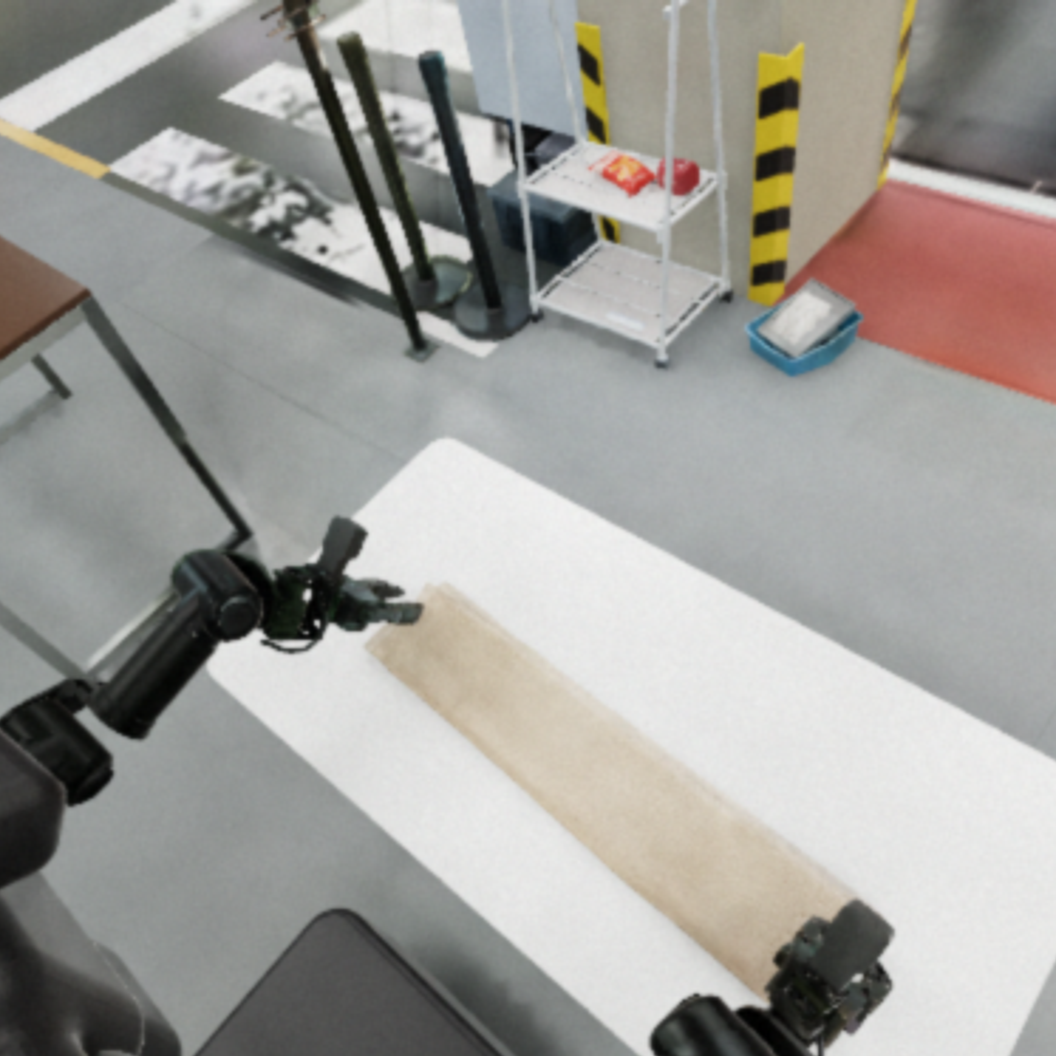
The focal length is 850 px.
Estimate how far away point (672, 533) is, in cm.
237.0
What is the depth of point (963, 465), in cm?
234.5
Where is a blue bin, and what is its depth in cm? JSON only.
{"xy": [816, 338], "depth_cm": 261.0}
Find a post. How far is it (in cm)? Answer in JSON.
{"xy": [491, 298], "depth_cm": 297.6}
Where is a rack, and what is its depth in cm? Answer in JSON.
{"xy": [598, 293], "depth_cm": 290.1}
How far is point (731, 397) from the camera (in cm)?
263.7
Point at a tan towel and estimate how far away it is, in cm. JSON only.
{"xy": [649, 791], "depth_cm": 113.7}
